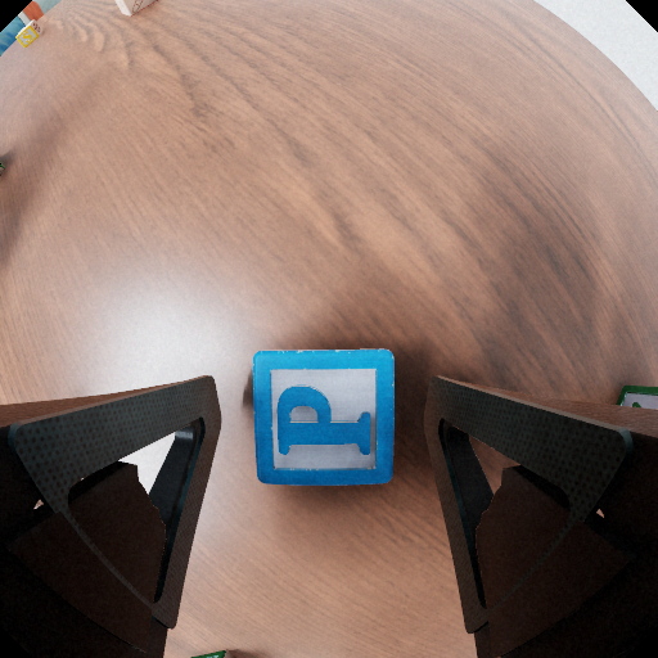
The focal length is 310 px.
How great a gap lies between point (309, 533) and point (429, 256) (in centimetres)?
10.3

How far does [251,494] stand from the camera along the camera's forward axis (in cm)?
9.0

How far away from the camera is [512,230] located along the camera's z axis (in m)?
0.098

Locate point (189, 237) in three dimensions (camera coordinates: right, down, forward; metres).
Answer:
(-0.050, -0.033, 0.098)

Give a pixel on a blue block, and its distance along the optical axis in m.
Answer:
(347, 438), 0.062 m

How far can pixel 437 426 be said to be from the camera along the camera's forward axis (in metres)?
0.070

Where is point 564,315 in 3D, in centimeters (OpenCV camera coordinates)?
(9.2, -0.5, 9.4)

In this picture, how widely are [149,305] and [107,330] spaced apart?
23 millimetres

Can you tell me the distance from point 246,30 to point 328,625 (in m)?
0.299

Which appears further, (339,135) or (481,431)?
(339,135)

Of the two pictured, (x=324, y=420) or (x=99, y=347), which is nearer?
(x=324, y=420)

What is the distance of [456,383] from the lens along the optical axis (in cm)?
6.0

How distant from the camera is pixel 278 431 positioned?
6.2 cm

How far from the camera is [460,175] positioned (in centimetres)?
10.0

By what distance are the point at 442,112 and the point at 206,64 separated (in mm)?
121

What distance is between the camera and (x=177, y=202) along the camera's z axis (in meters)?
0.099

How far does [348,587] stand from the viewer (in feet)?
0.281
